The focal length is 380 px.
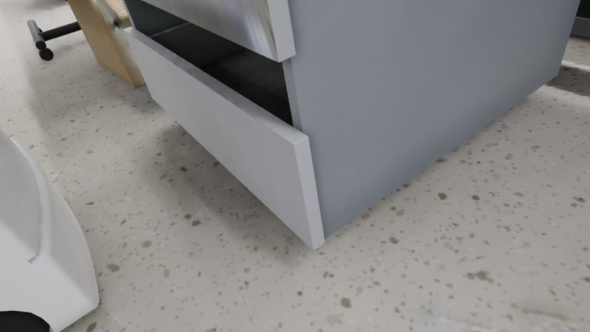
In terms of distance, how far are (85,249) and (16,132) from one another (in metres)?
0.67

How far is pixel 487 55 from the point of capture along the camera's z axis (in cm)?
55.3

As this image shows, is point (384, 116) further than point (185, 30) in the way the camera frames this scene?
No

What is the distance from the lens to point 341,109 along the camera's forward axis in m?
0.42

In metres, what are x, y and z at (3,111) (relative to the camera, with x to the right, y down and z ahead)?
(-0.881, -0.165, 1.160)

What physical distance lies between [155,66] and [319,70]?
0.45 metres

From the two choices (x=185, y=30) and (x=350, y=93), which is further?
(x=185, y=30)

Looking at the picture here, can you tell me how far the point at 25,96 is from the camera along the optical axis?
4.011 feet

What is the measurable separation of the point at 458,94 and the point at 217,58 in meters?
0.56

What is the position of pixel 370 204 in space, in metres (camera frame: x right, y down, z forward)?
(0.107, 0.055, 0.544)

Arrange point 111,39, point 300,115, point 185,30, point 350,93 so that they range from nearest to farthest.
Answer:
point 300,115, point 350,93, point 185,30, point 111,39

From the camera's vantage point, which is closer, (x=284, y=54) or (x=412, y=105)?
(x=284, y=54)

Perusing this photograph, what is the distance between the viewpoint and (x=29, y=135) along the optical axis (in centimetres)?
101.6

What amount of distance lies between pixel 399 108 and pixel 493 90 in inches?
9.00

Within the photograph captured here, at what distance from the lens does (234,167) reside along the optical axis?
1.980 ft

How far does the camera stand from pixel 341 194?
49.0 centimetres

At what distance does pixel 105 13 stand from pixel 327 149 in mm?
882

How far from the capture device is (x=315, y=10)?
0.34 m

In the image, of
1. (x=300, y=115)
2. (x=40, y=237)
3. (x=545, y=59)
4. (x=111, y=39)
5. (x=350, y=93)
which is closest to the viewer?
(x=300, y=115)

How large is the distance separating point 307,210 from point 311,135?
9.2 centimetres

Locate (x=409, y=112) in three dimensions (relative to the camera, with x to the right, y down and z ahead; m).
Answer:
(0.149, -0.069, 0.500)

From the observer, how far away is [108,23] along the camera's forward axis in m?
1.03

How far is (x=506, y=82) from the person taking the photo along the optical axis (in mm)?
624
